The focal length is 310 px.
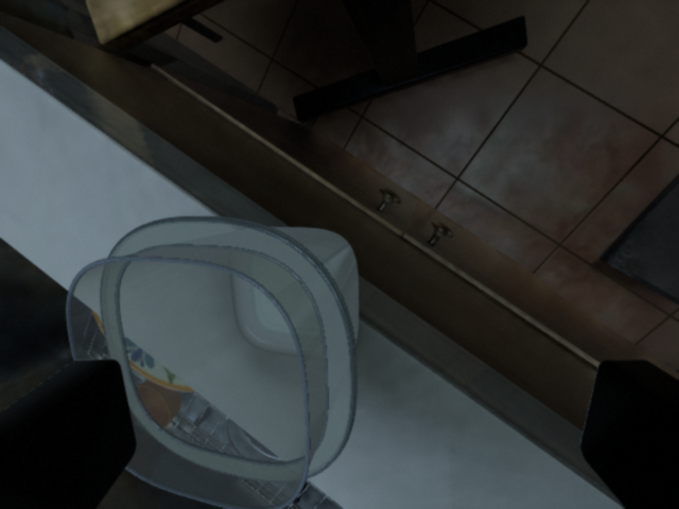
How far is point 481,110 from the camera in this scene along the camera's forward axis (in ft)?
2.869

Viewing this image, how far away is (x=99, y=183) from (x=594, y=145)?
3.502 feet

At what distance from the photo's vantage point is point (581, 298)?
91.6 centimetres

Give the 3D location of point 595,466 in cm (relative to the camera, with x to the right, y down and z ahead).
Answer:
(4.6, 3.8, 5.6)

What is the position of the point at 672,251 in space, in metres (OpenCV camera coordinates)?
(0.880, -0.007, 0.828)

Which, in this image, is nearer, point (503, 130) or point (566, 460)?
point (566, 460)

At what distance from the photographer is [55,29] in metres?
0.391

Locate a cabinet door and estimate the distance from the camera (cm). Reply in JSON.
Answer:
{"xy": [383, 209], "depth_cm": 39.9}

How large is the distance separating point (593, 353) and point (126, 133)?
1.605 ft

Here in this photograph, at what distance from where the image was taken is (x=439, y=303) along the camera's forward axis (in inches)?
9.68

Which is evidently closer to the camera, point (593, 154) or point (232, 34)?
point (593, 154)

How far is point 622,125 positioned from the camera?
79.9 cm

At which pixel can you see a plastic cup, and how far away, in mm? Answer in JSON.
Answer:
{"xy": [186, 344], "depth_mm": 109}

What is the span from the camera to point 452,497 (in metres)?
0.131

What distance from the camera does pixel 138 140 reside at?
149 millimetres

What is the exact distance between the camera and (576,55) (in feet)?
2.596

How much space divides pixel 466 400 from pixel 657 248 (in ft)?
3.526

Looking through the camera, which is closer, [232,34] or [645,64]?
[645,64]

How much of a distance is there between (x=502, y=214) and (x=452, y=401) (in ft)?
3.042
